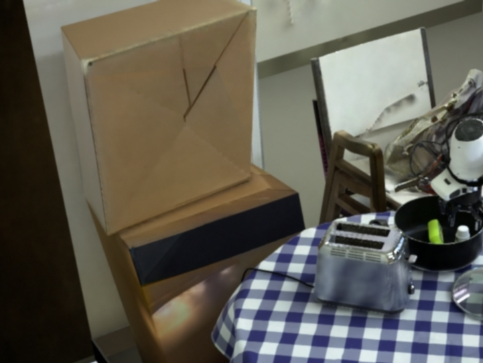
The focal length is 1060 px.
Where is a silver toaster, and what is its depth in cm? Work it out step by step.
Position in the image: (360, 282)
Edges: (316, 260), (411, 273)
Span in the image = √((411 − 316)² + (273 − 260)²) = 96 px
Real span ≈ 24.7 cm
Distance from the camera = focal length × real span ÷ span in the image = 1060 × 24.7 ÷ 96 = 272.7 cm
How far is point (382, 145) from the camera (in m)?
3.836
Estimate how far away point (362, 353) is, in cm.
258.8
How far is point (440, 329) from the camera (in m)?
2.637
